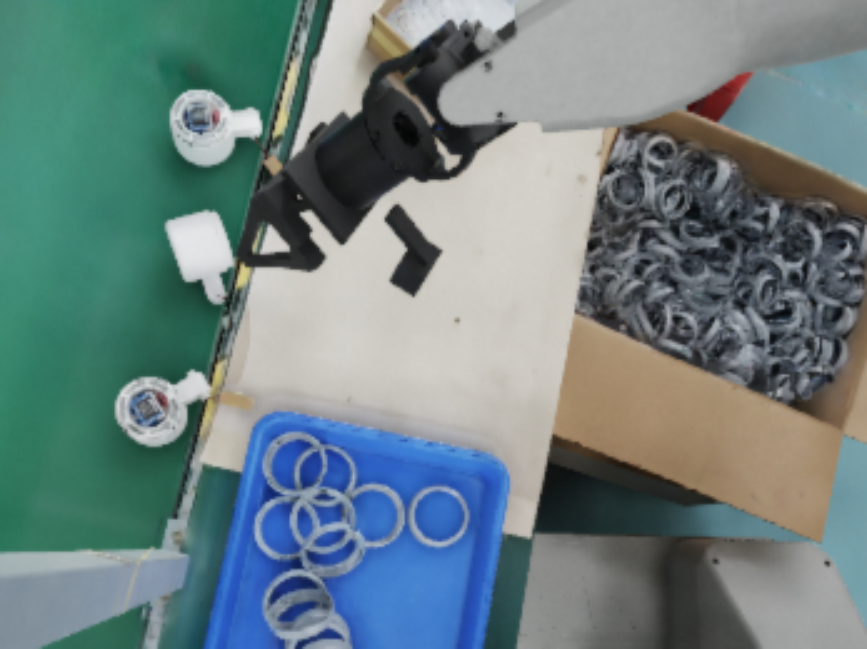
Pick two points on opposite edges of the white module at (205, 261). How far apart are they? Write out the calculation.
True span ≈ 8.5 cm
Endpoints: (190, 214), (220, 304)
Apparent span = √((220 - 190)² + (304 - 214)²) = 95 px
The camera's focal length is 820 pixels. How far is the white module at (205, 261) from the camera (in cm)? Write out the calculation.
Depth = focal length × true span / apparent span = 820 × 8.5 / 95 = 73.4 cm
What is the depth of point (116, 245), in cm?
79.4
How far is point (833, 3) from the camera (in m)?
0.452
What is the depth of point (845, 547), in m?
1.659
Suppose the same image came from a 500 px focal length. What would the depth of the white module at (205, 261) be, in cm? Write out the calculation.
Depth = focal length × true span / apparent span = 500 × 8.5 / 95 = 44.7 cm
